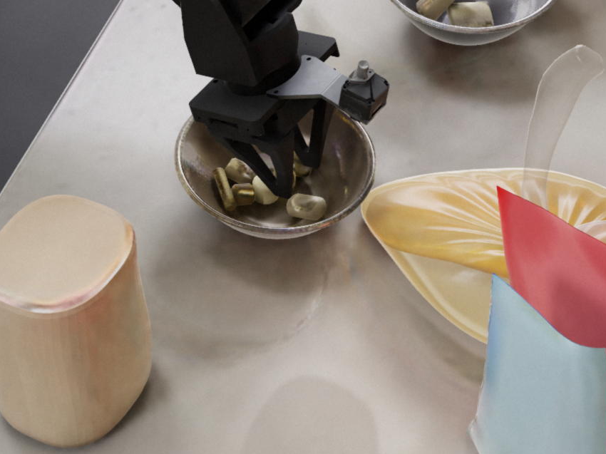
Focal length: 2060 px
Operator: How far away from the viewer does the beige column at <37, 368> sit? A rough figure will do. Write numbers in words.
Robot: four feet
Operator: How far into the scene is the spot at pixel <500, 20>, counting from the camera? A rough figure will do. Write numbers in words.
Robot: six feet
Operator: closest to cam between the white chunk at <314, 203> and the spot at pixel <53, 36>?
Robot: the white chunk at <314, 203>
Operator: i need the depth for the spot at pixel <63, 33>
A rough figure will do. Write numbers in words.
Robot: eight feet
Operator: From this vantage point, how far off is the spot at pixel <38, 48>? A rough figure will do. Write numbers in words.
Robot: eight feet
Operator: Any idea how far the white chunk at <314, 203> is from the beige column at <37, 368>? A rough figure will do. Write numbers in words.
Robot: one foot
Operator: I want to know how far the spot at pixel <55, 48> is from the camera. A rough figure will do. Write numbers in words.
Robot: eight feet
